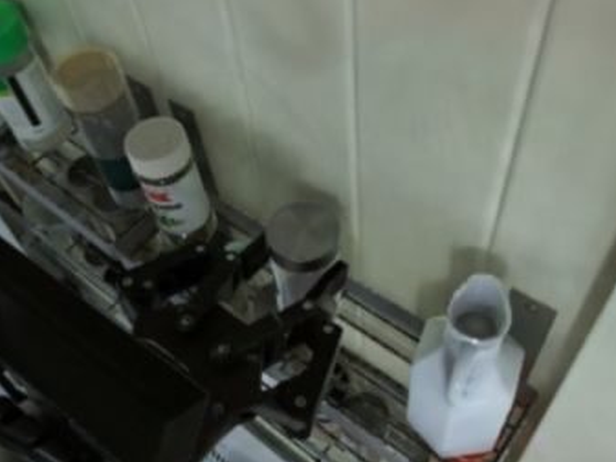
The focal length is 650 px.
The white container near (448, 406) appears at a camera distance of 13.6in.
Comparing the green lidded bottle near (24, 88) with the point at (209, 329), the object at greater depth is the green lidded bottle near (24, 88).
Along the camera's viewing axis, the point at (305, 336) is 14.7in out.
